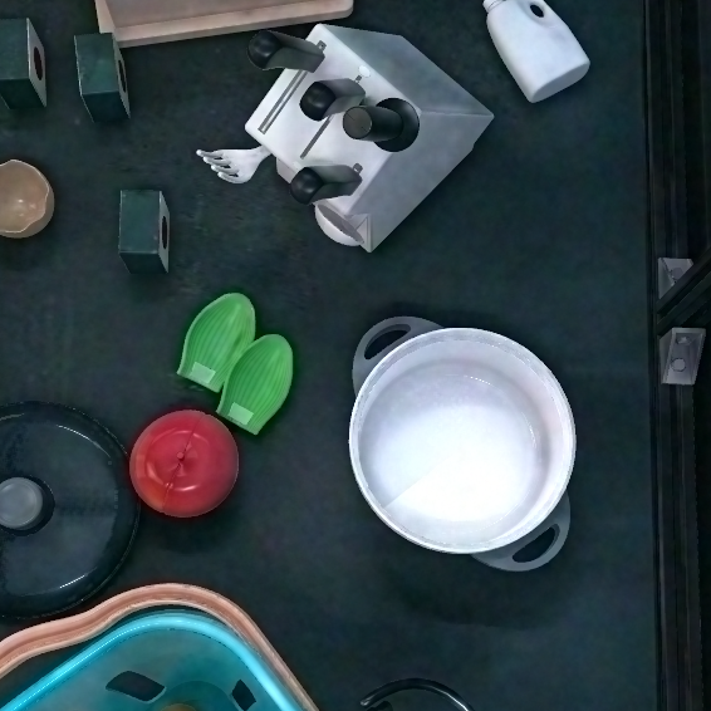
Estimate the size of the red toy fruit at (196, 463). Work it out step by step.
Real span ~ 5.5 cm
Opposite edges: (129, 463), (238, 463)
Apparent span = 238 - 129 = 109 px
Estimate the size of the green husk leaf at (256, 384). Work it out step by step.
Real span ~ 5.5 cm
Opposite edges: (237, 424), (281, 336)
Apparent span = sqrt((281 - 237)**2 + (424 - 336)**2) = 98 px
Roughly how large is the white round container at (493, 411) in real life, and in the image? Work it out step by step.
Real span ~ 11.8 cm
Opposite edges: (349, 435), (575, 452)
Apparent span = sqrt((575 - 349)**2 + (452 - 435)**2) = 227 px
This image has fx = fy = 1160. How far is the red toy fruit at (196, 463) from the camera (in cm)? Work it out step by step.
Depth = focal length * real span / apparent span = 1160 * 5.5 / 109 = 58.5 cm
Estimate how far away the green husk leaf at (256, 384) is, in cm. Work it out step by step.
Depth = focal length * real span / apparent span = 1160 * 5.5 / 98 = 65.1 cm
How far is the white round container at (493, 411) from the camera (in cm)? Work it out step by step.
Depth = focal length * real span / apparent span = 1160 * 11.8 / 227 = 60.3 cm
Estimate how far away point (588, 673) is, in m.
0.63
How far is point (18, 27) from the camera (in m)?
0.64
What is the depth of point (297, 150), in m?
0.56
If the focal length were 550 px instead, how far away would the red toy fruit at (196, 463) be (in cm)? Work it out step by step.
Depth = focal length * real span / apparent span = 550 * 5.5 / 109 = 27.8 cm
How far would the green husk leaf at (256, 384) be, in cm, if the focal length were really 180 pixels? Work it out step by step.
Depth = focal length * real span / apparent span = 180 * 5.5 / 98 = 10.1 cm
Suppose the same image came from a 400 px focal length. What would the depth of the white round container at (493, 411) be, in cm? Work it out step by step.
Depth = focal length * real span / apparent span = 400 * 11.8 / 227 = 20.8 cm
